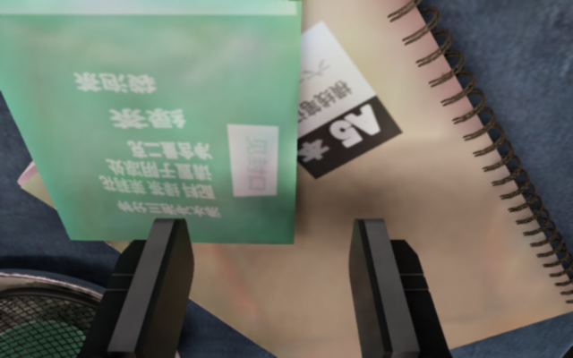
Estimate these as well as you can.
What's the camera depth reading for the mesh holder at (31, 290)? I'd estimate 205 millimetres.
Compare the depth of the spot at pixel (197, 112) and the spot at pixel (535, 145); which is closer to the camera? The spot at pixel (197, 112) is closer to the camera.
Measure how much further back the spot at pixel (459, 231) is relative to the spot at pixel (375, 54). 46 millimetres.
